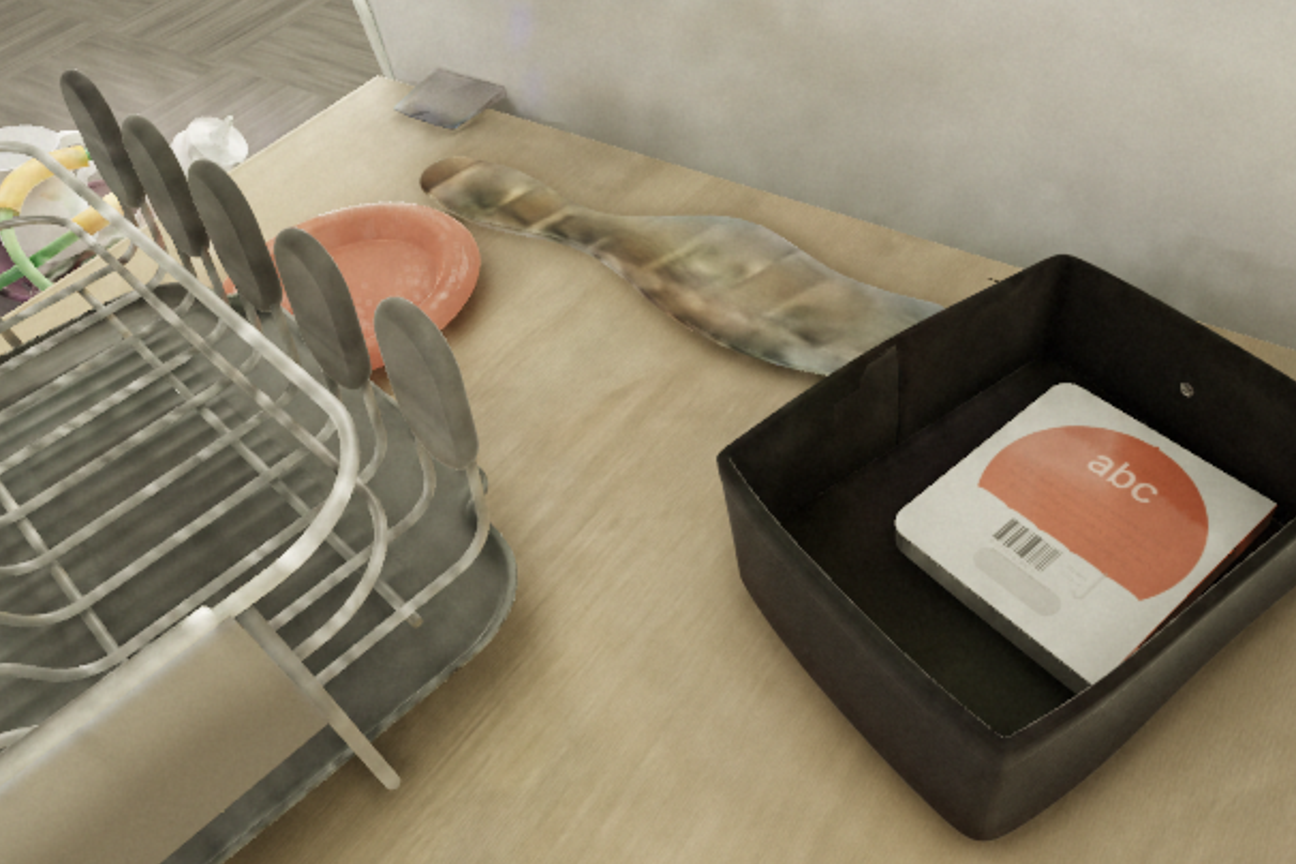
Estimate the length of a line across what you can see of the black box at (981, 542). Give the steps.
True span ≈ 18.3 cm
Edges: (821, 690), (1212, 330)
Span in pixels = sqrt((1212 - 821)^2 + (690 - 330)^2) = 531 px
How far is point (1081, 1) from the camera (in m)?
0.402
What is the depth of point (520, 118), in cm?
60.9
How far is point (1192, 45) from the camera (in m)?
0.390
